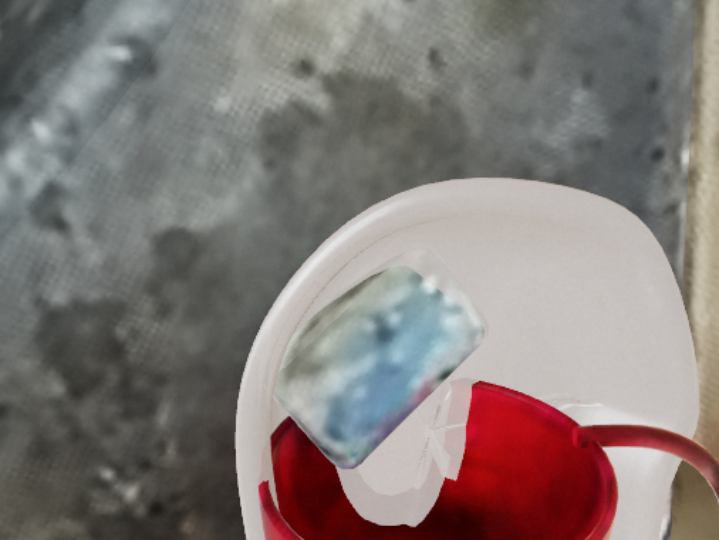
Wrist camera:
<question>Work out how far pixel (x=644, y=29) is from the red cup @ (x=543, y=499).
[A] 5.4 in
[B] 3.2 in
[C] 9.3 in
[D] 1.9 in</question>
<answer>B</answer>
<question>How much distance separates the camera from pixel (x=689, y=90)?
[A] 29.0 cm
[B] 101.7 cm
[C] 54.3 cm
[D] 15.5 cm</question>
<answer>D</answer>
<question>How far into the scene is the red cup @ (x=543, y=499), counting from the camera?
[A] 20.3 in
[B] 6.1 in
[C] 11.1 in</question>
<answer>B</answer>
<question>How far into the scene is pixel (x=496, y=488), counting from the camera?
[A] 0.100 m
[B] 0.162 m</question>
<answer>B</answer>
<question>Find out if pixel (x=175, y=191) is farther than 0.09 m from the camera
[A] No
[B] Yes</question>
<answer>B</answer>
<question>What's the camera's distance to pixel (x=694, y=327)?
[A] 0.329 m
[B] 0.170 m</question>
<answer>B</answer>
